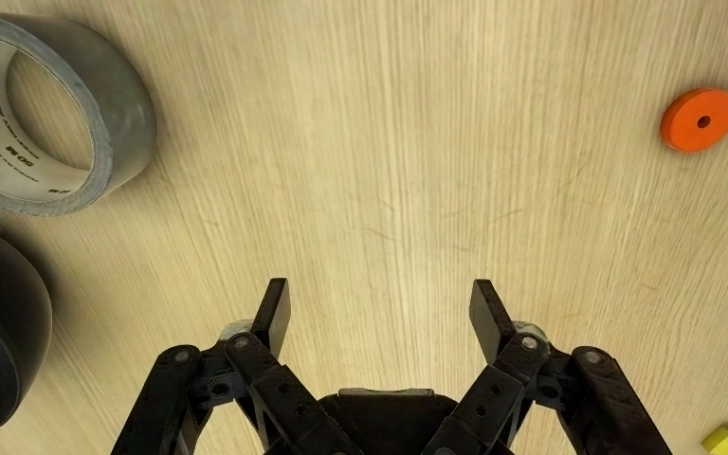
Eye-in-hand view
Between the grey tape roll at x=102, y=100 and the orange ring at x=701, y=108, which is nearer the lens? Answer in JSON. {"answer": "grey tape roll"}
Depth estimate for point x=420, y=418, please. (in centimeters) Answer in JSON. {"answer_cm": 10.8}
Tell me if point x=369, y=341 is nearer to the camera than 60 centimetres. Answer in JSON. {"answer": true}
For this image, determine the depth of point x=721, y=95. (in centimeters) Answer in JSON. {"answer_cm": 21.5}
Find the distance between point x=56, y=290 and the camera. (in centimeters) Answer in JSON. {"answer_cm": 28.2}
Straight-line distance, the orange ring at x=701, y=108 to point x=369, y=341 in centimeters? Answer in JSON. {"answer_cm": 26.6}
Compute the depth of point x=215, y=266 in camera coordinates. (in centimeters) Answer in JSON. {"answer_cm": 27.4}
